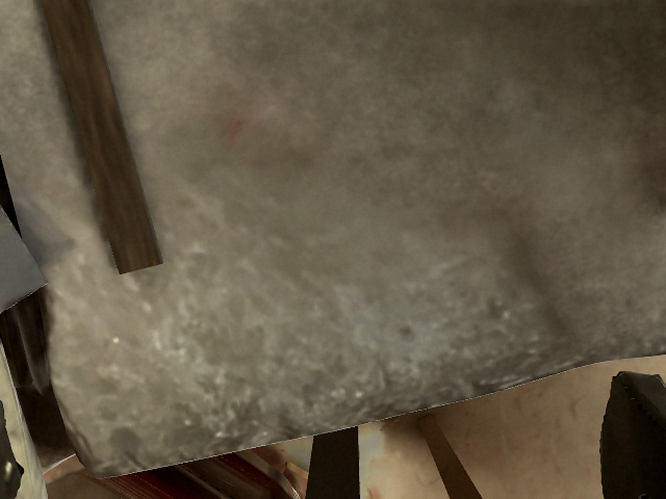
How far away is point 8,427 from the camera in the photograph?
0.38 metres

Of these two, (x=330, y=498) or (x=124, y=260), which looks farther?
(x=330, y=498)

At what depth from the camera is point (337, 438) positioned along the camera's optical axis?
76.3 centimetres

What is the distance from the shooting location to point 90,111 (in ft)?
1.18

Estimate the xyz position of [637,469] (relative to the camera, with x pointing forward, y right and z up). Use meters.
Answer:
(0.083, 0.033, -0.024)

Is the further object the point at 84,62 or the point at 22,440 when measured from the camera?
the point at 22,440

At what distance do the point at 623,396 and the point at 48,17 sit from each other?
0.34m

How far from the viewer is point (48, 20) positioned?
35.4 centimetres

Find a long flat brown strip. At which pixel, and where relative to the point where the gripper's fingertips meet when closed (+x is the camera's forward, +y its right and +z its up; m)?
(131, 208), offset (0.268, -0.091, 0.039)

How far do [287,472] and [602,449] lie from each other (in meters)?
1.00

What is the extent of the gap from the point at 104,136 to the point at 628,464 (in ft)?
1.04

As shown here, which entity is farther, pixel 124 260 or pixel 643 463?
pixel 124 260

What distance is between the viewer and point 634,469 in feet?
0.28

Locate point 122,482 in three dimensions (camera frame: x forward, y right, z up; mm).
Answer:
(938, -254, -282)

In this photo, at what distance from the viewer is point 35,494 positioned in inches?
15.50

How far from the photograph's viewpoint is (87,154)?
1.183ft

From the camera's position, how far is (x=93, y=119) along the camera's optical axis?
359 millimetres
